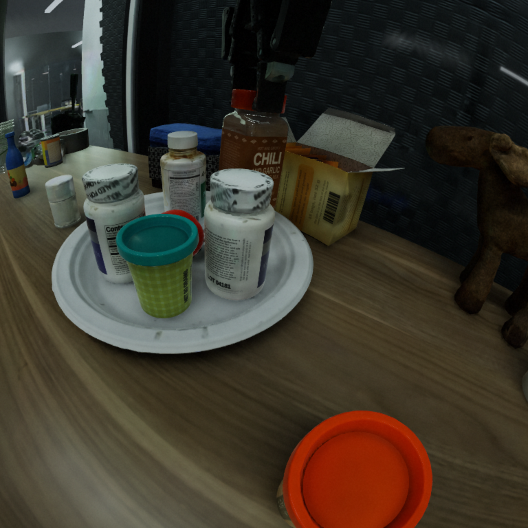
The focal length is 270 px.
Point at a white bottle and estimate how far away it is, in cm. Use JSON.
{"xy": [232, 240], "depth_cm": 16.1}
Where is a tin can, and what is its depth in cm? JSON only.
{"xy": [53, 160], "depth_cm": 44.1}
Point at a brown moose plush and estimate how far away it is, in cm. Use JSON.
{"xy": [502, 223], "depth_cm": 15.8}
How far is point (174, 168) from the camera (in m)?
0.209
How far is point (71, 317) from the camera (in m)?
0.138
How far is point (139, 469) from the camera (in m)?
0.095
